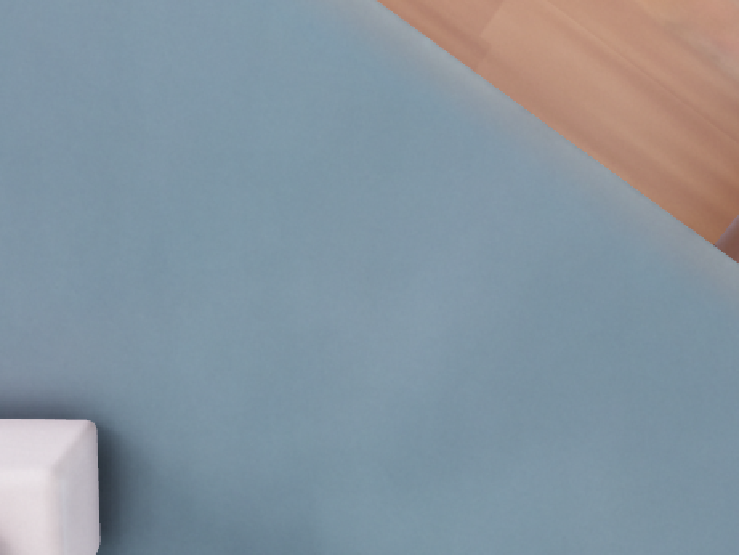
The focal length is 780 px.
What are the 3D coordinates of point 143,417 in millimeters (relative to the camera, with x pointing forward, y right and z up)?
(131, -40, -25)

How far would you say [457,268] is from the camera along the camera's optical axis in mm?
138

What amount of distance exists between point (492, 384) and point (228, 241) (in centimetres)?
5.2

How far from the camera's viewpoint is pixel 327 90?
0.434ft

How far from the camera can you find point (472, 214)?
13.8cm

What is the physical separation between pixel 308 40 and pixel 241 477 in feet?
0.241

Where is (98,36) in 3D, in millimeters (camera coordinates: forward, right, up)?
(126, -44, 38)

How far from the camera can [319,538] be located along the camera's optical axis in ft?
0.453

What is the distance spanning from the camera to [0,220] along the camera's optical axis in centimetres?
12.5

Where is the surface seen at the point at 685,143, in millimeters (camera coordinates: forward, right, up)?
(923, 316, 128)

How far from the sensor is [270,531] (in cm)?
13.6

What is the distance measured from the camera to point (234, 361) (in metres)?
0.133

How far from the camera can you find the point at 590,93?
0.903m

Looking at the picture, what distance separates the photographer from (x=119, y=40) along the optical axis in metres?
0.127
